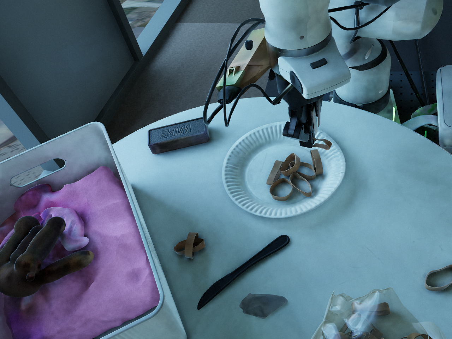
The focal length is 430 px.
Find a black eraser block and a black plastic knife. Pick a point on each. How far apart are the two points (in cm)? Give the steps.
Black eraser block: at (201, 131), depth ≈ 86.9 cm
Black plastic knife: at (281, 239), depth ≈ 71.1 cm
Difference in the image plane ≈ 24.0 cm
Depth difference = 86.9 - 71.1 = 15.8 cm
Total distance = sqrt(difference in the image plane^2 + depth difference^2) = sqrt(24.0^2 + 15.8^2) = 28.7 cm
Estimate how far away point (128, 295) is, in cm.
65.4
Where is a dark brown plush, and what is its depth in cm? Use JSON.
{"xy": [35, 243], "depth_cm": 63.5}
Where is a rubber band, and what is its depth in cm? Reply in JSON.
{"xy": [291, 171], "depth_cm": 77.3}
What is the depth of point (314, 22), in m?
0.520
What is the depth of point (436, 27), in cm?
126.8
